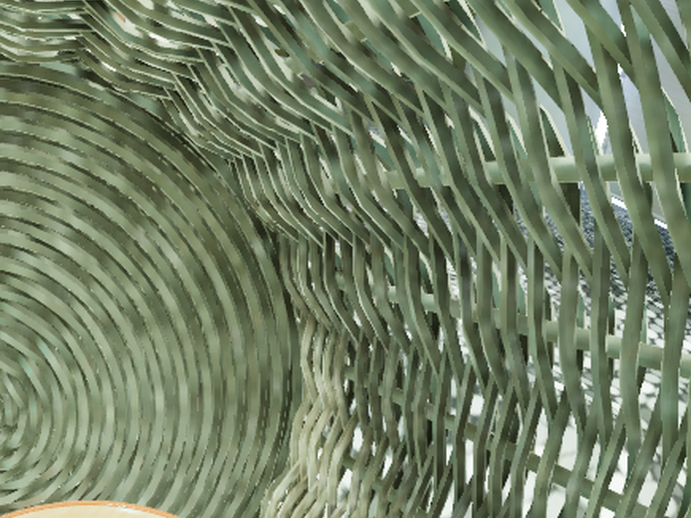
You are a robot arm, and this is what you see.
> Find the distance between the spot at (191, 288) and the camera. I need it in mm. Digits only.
132
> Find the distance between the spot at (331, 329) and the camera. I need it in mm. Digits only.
136
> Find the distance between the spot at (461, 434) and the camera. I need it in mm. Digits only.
100
